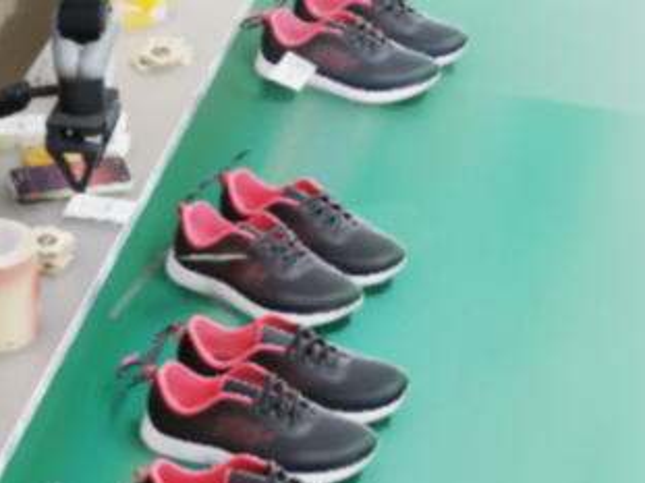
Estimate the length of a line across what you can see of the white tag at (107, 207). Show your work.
True span ~ 7.9 cm
Edges: (70, 202), (132, 211)
Span in pixels = sqrt((132 - 70)**2 + (211 - 202)**2) = 63 px
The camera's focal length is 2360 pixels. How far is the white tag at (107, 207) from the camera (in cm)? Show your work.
Depth = focal length * true span / span in pixels = 2360 * 7.9 / 63 = 295.9 cm
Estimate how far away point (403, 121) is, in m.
3.108
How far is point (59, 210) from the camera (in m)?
2.916
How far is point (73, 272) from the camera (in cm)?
279.2
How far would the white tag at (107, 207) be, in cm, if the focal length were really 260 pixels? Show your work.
Depth = focal length * true span / span in pixels = 260 * 7.9 / 63 = 32.6 cm
